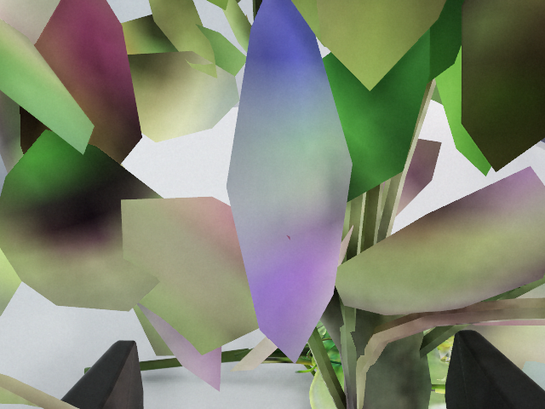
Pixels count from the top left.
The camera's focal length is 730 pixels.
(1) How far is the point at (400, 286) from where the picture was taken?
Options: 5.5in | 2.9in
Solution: 2.9in
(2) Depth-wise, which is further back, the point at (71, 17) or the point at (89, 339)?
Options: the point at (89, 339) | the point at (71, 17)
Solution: the point at (89, 339)
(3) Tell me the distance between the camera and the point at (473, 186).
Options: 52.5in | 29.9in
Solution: 29.9in
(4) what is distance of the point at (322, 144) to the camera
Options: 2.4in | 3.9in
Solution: 2.4in
